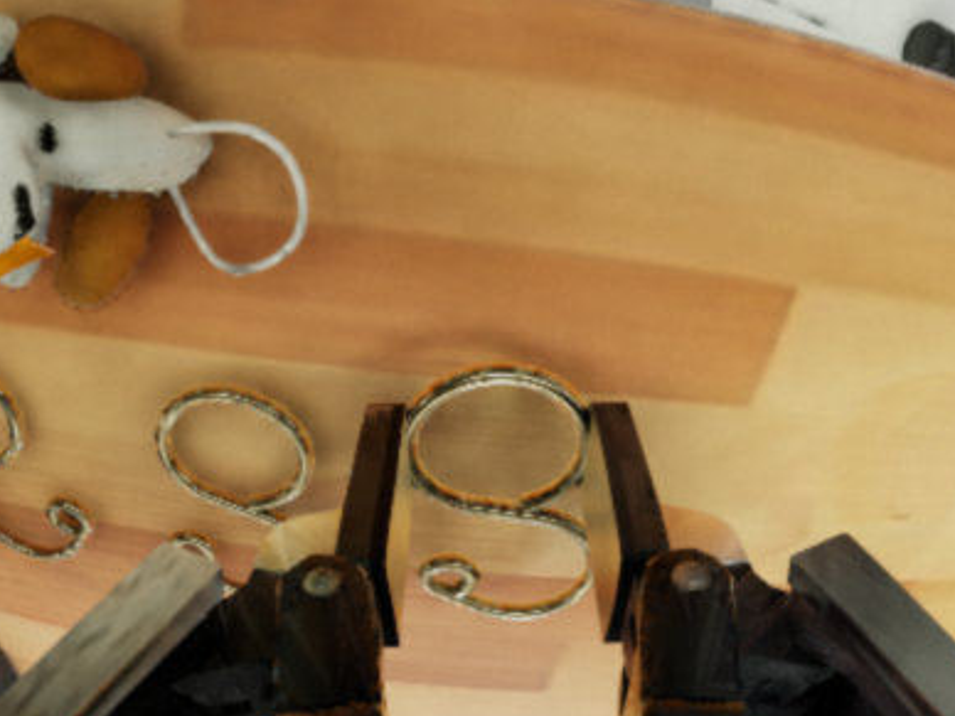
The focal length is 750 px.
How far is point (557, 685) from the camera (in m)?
0.216
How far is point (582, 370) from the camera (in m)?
0.148
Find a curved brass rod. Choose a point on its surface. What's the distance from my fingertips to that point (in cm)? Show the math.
Where the fingertips would meet: pixel (496, 444), depth ≈ 13.4 cm
Curved brass rod: pixel (429, 584), depth ≈ 15.2 cm
Ahead = object depth − fingertip depth = 15.2 − 13.4 = 1.8 cm
Right of the fingertips ≈ -1.3 cm
Down from the fingertips ≈ 3.3 cm
Straight-line distance = √(ahead² + right² + down²) = √(1.8² + (-1.3)² + 3.3²) = 4.0 cm
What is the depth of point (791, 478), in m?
0.166
